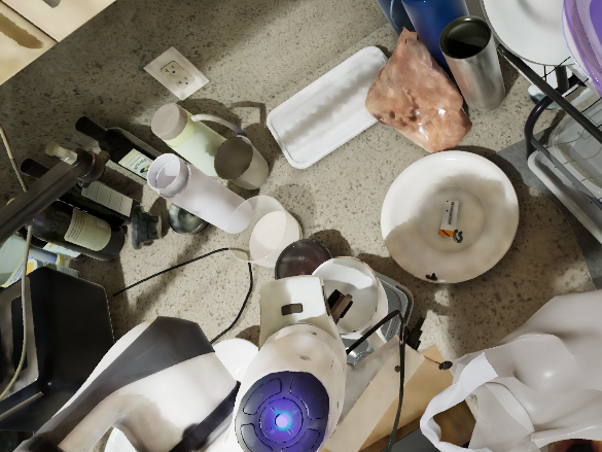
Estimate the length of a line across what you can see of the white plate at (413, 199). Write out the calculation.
True span ≈ 22.6 cm
Edge pixels: (381, 216), (518, 216)
Span in the image = 518 - 381 = 137 px
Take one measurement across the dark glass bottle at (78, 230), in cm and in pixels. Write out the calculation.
True span ≈ 8.0 cm
Edge pixels: (72, 250), (85, 212)
Span in the image = √((85 - 72)² + (250 - 212)²) = 40 px
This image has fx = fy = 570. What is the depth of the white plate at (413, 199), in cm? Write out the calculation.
Distance from the camera = focal length × true span / span in the image = 570 × 22.6 / 137 = 94.0 cm
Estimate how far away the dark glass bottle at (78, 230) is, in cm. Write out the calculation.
Distance from the camera = focal length × true span / span in the image = 570 × 8.0 / 40 = 114.0 cm
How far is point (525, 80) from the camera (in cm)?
101.7
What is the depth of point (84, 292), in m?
1.113
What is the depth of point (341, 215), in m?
1.053
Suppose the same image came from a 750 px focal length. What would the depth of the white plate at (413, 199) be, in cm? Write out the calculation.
Distance from the camera = focal length × true span / span in the image = 750 × 22.6 / 137 = 123.7 cm
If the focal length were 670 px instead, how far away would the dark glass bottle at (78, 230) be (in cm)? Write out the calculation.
Distance from the camera = focal length × true span / span in the image = 670 × 8.0 / 40 = 134.0 cm
